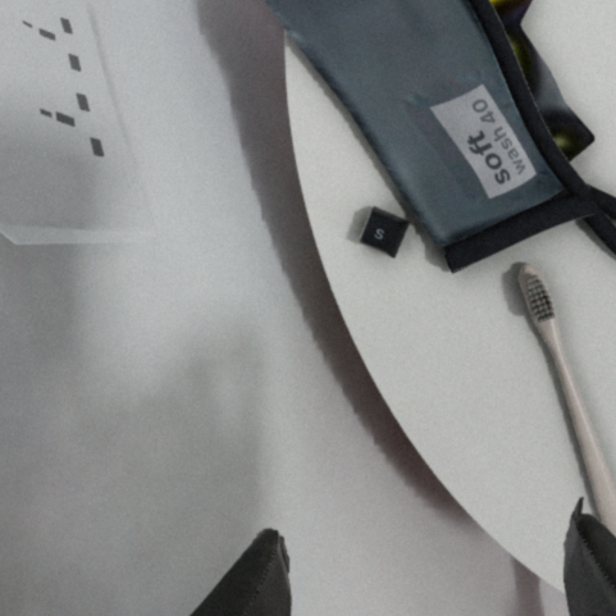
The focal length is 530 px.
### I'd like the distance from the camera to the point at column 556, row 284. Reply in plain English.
The distance between the lens and the point at column 556, row 284 is 0.213 m.

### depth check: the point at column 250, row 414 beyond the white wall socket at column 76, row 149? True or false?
true

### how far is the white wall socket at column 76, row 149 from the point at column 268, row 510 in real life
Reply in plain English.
The segment joining the point at column 268, row 510 and the white wall socket at column 76, row 149 has a length of 0.146 m.

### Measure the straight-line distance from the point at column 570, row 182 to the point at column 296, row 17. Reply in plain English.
The point at column 296, row 17 lies at a distance from the point at column 570, row 182 of about 0.144 m.

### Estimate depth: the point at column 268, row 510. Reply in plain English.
Seen from the camera, the point at column 268, row 510 lies at a depth of 0.196 m.

